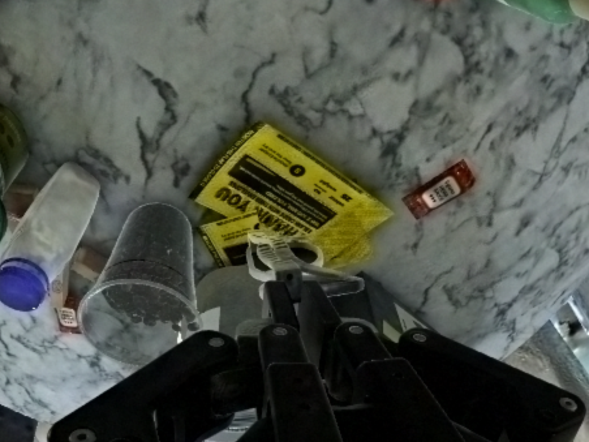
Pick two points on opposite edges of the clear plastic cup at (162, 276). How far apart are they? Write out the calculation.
Real size ~ 13.6 cm
Endpoints: (115, 362), (191, 226)
Size in the image = sqrt((191 - 115)**2 + (362 - 226)**2) = 156 px
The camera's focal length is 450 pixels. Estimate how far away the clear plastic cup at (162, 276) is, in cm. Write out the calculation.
Distance from the camera = focal length * real size / size in the image = 450 * 13.6 / 156 = 39.2 cm
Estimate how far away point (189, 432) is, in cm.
11.5
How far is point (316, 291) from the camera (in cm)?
15.7
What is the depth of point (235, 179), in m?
0.377
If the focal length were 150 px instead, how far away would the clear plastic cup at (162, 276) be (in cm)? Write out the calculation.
Distance from the camera = focal length * real size / size in the image = 150 * 13.6 / 156 = 13.1 cm
